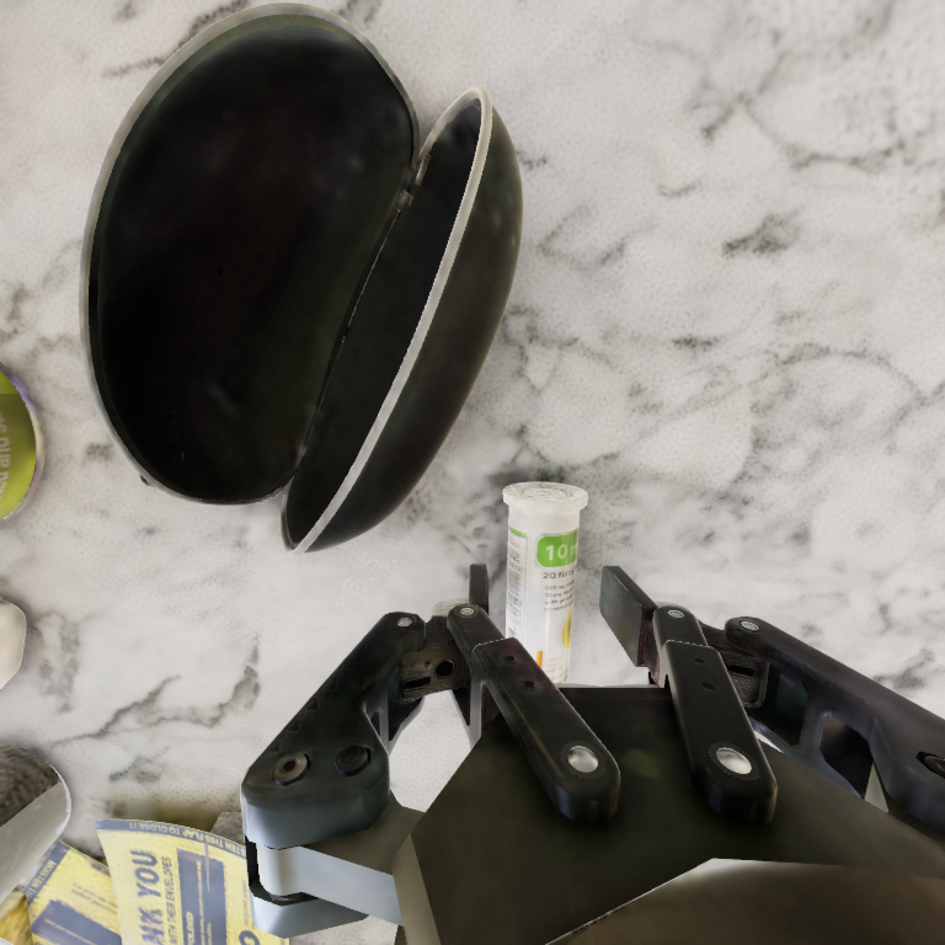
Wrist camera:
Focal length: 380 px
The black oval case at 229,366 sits 15.6 cm from the camera.
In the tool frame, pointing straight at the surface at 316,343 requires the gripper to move up.
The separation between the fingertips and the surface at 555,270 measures 13.2 cm.
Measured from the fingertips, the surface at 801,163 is 20.1 cm away.
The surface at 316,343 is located 13.7 cm from the end effector's fingertips.
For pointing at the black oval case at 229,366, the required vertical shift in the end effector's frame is up.
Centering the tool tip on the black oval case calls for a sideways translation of 12.8 cm to the left.
